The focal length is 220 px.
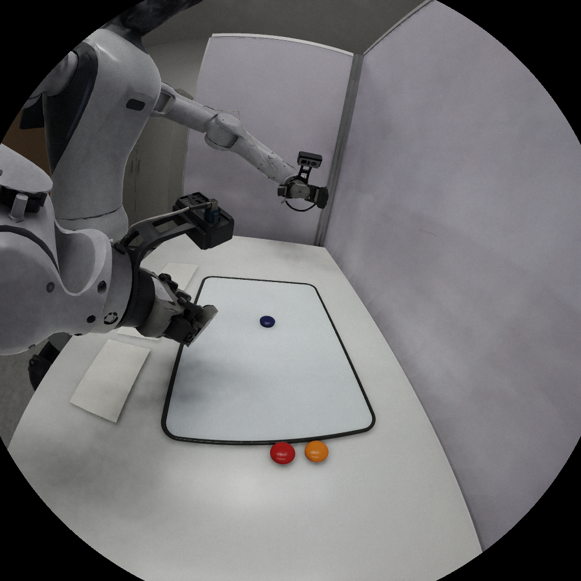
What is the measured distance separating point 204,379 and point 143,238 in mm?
219

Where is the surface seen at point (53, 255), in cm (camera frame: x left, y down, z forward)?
(12.2, -1.8, 6.8)

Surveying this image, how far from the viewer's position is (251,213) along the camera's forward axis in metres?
0.910

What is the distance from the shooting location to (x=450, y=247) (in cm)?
29.3

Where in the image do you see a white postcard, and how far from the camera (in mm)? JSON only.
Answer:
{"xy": [104, 401], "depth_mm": 206}

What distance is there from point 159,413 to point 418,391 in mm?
408

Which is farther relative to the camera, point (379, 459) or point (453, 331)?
point (453, 331)

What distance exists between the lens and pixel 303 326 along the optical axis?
1.459 ft

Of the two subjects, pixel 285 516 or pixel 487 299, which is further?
pixel 487 299

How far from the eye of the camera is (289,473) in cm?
19.9

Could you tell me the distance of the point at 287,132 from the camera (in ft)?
2.433

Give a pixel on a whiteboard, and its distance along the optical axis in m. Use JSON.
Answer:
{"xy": [273, 379], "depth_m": 0.318}

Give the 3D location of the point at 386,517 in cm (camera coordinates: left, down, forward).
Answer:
(-11.2, 26.5, 14.6)

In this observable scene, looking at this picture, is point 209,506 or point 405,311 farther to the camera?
point 405,311

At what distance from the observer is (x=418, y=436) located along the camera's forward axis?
25.1cm

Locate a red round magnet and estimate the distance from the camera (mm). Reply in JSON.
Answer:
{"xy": [280, 453], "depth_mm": 212}

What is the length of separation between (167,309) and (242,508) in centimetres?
22.2

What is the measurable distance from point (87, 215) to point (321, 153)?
2.776 ft

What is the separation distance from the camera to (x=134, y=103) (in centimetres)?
27.8

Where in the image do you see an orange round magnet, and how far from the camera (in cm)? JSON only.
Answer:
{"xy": [313, 449], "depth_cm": 22.1}

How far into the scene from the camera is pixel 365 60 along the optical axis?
1.699 feet
